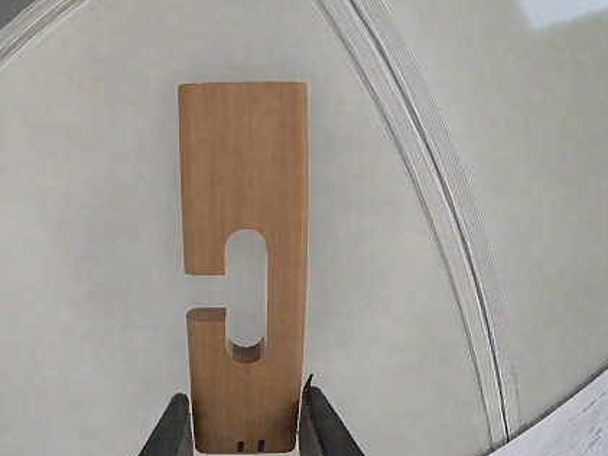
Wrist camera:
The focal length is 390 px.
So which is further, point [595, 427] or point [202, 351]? point [595, 427]
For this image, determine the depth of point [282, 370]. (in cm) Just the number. 9
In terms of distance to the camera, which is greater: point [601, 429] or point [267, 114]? point [601, 429]
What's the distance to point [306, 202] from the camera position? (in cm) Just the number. 8
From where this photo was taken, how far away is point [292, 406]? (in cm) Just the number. 9
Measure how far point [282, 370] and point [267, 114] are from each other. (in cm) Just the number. 6
